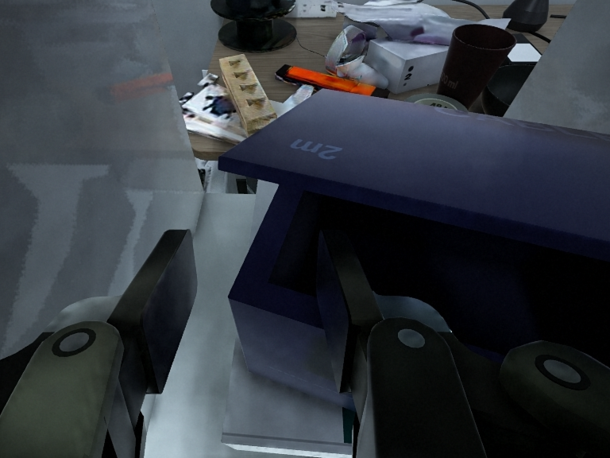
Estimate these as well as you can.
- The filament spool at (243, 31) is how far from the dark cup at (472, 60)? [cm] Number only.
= 51.6
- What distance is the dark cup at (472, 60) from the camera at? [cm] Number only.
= 51.8
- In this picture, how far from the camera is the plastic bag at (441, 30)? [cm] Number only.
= 66.8
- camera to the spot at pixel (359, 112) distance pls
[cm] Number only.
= 13.8
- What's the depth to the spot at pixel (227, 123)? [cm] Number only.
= 57.0
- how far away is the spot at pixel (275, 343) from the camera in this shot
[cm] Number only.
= 13.0
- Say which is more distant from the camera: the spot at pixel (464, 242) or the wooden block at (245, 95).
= wooden block at (245, 95)
